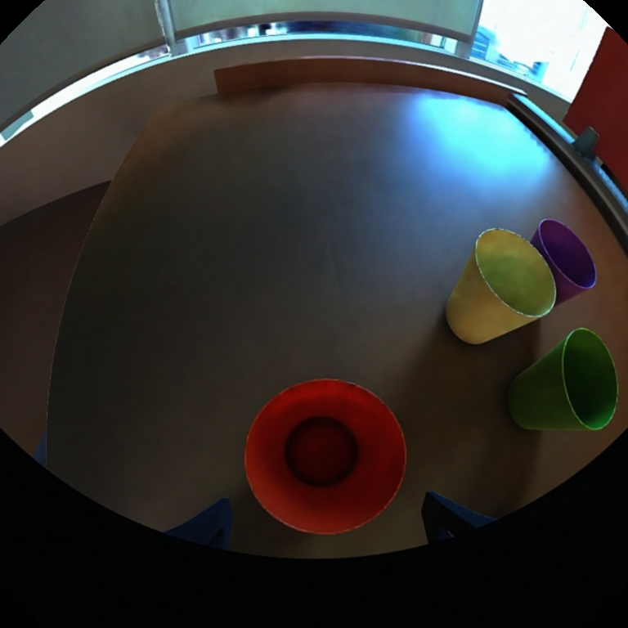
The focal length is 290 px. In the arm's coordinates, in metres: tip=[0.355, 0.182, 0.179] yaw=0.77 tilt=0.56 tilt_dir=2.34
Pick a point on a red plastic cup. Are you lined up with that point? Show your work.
Red plastic cup: at (306, 437)
Where the gripper would land: (321, 484)
Error right in the image ≈ -0.011 m
Error up in the image ≈ 0.037 m
Image right, in the arm's axes = (cos(yaw), sin(yaw)) = (cos(0.77), sin(0.77)) = (0.718, 0.696)
Image up, in the arm's axes = (-sin(yaw), cos(yaw)) = (-0.696, 0.718)
Move = error right * image right + error up * image up = -0.011 * (0.718, 0.696) + 0.037 * (-0.696, 0.718) = (-0.034, 0.019) m
Goal = tip + move = (0.355, 0.182) + (-0.034, 0.019) = (0.321, 0.201) m
Length of the move = sqrt((-0.034)^2 + 0.019^2) = 0.039 m
Lined up (within 0.02 m)? 0.039 >= 0.02, so no
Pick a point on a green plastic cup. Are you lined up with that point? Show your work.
Green plastic cup: at (563, 396)
Where the gripper would land: (321, 484)
Error right in the image ≈ 0.159 m
Error up in the image ≈ 0.042 m
Image right, in the arm's axes = (cos(yaw), sin(yaw)) = (cos(0.77), sin(0.77)) = (0.718, 0.696)
Image up, in the arm's axes = (-sin(yaw), cos(yaw)) = (-0.696, 0.718)
Move = error right * image right + error up * image up = 0.159 * (0.718, 0.696) + 0.042 * (-0.696, 0.718) = (0.085, 0.141) m
Goal = tip + move = (0.355, 0.182) + (0.085, 0.141) = (0.440, 0.323) m
Length of the move = sqrt(0.085^2 + 0.141^2) = 0.165 m
Lined up (within 0.02 m)? 0.165 >= 0.02, so no
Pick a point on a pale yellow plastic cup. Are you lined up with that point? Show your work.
Pale yellow plastic cup: at (497, 293)
Where the gripper would land: (321, 484)
Error right in the image ≈ 0.169 m
Error up in the image ≈ 0.153 m
Image right, in the arm's axes = (cos(yaw), sin(yaw)) = (cos(0.77), sin(0.77)) = (0.718, 0.696)
Image up, in the arm's axes = (-sin(yaw), cos(yaw)) = (-0.696, 0.718)
Move = error right * image right + error up * image up = 0.169 * (0.718, 0.696) + 0.153 * (-0.696, 0.718) = (0.015, 0.227) m
Goal = tip + move = (0.355, 0.182) + (0.015, 0.227) = (0.370, 0.409) m
Length of the move = sqrt(0.015^2 + 0.227^2) = 0.227 m
Lined up (within 0.02 m)? 0.227 >= 0.02, so no
